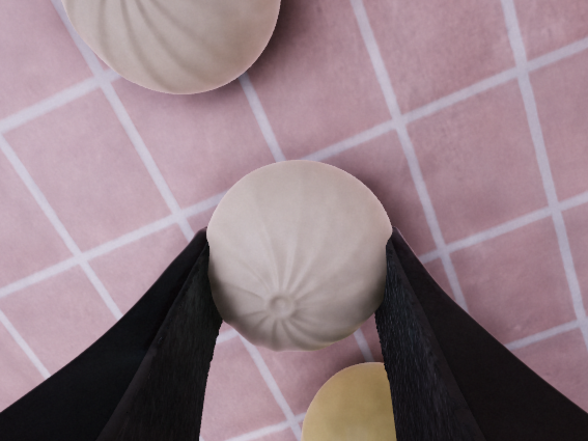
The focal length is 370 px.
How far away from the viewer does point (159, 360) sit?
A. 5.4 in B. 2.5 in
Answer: B.
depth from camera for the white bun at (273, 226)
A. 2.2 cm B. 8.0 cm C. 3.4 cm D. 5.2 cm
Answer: B.
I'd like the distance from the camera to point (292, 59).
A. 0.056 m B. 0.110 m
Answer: B.
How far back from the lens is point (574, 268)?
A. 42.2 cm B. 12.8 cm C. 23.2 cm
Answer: B.
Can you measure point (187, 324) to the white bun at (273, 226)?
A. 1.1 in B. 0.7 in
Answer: A.
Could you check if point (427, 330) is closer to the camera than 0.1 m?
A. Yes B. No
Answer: A.
